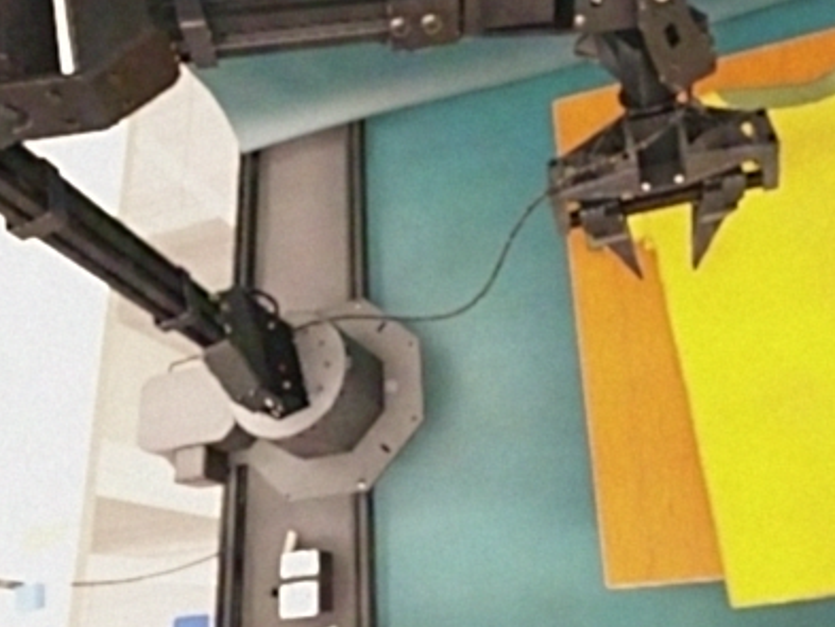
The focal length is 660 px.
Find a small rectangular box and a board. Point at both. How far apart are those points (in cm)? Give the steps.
Small rectangular box: pixel (309, 587), depth ≈ 62.9 cm
Board: pixel (632, 492), depth ≈ 49.9 cm
Gap in the image plane ≈ 30.5 cm
Depth gap = 62.9 − 49.9 = 13.0 cm
Straight-line distance = √(gap in the image plane² + depth gap²) = √(30.5² + 13.0²) = 33.2 cm
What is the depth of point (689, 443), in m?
0.498
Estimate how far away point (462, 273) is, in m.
0.719
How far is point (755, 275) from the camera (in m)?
0.518
